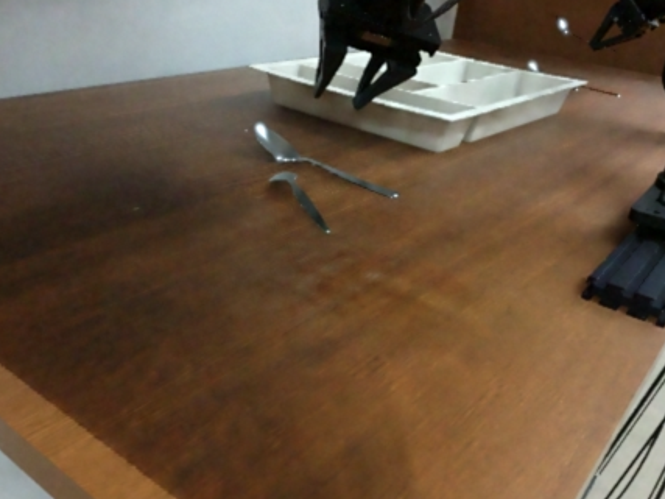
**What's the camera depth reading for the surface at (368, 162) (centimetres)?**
About 76.2 centimetres

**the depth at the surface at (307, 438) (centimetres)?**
About 33.1 centimetres

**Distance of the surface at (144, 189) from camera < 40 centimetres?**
Nope

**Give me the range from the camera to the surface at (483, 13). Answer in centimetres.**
About 176.8 centimetres

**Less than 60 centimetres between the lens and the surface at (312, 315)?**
Yep

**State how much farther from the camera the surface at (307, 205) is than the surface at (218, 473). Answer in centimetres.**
About 30.0 centimetres

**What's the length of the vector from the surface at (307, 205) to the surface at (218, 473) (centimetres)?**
About 33.5 centimetres

